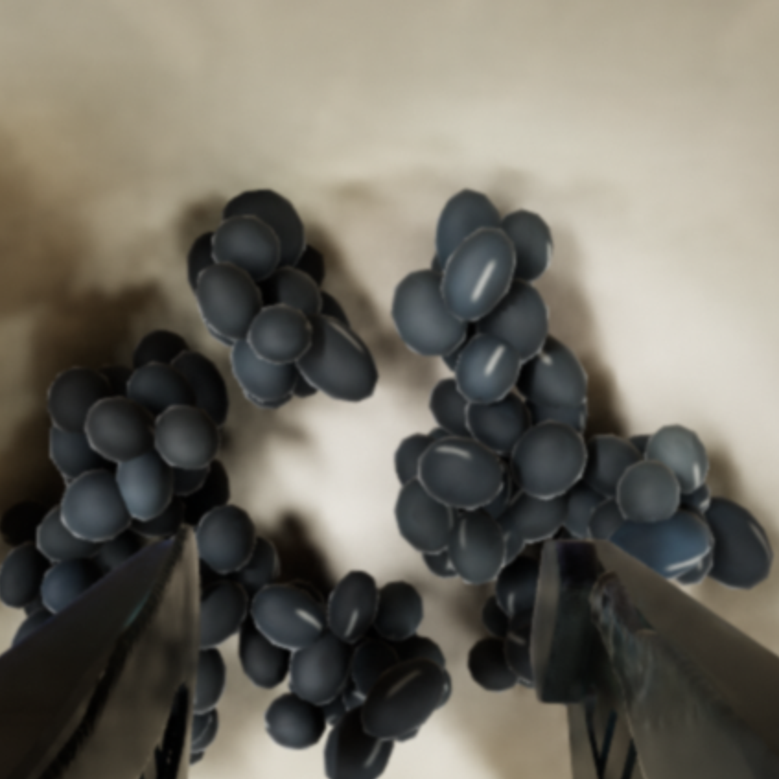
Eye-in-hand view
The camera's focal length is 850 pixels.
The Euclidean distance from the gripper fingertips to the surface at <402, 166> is 2.1 inches.
